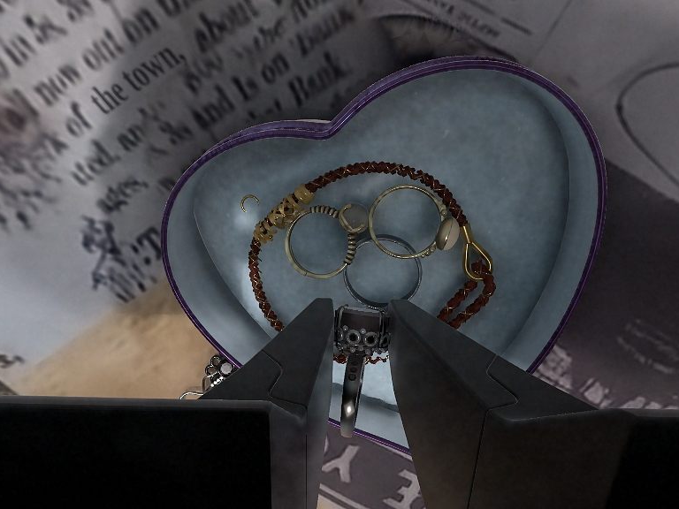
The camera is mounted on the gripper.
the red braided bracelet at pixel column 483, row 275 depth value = 12.0 cm
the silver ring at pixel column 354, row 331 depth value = 10.1 cm
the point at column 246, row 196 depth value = 12.4 cm
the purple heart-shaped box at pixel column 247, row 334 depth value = 14.0 cm
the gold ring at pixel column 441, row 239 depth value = 11.6 cm
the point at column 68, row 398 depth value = 3.6 cm
